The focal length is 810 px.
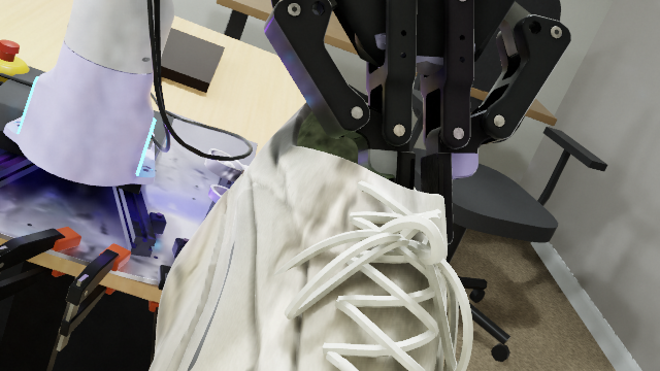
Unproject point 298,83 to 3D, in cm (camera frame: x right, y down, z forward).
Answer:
(-1.3, -4.3, 34.2)

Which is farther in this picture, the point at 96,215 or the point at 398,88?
the point at 96,215

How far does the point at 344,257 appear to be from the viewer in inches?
9.94

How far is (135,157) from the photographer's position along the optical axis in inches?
38.65

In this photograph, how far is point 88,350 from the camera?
158.4 cm

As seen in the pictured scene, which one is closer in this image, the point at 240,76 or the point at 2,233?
the point at 2,233

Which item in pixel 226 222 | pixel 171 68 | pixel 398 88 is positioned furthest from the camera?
pixel 171 68

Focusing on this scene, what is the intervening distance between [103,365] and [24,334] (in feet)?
1.487

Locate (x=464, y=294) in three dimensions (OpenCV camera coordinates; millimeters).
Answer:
(43, 35, 262)

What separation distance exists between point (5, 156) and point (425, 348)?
0.854 metres

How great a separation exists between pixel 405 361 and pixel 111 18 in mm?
730

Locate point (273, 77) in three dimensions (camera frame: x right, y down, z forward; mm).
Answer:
(-127, -244, 1842)

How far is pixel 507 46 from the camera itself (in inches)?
14.18

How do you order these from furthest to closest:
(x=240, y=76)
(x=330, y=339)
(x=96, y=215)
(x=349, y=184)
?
(x=240, y=76)
(x=96, y=215)
(x=349, y=184)
(x=330, y=339)

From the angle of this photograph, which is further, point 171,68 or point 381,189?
point 171,68

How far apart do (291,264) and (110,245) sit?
697 millimetres

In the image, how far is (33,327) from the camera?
3.698 feet

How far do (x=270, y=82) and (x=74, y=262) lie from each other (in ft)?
3.125

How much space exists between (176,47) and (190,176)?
54.8cm

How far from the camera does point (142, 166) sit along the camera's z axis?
3.384 ft

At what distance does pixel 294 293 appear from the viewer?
0.872 ft

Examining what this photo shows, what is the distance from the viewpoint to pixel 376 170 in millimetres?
331

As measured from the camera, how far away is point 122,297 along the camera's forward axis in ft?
5.862
